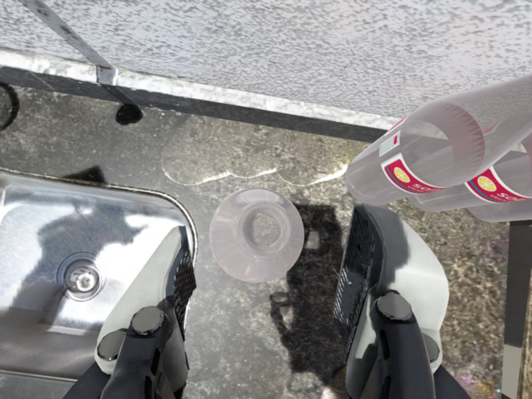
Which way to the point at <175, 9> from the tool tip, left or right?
Left

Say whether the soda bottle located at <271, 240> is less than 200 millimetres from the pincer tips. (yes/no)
No

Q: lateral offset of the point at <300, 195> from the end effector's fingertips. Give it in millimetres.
51 millimetres to the right

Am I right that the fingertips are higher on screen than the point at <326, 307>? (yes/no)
Yes

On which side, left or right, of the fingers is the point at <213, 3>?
Left

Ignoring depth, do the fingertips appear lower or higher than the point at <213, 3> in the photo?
Lower

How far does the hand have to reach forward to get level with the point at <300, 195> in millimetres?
Approx. 285 millimetres

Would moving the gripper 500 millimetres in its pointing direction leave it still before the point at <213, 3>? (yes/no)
No

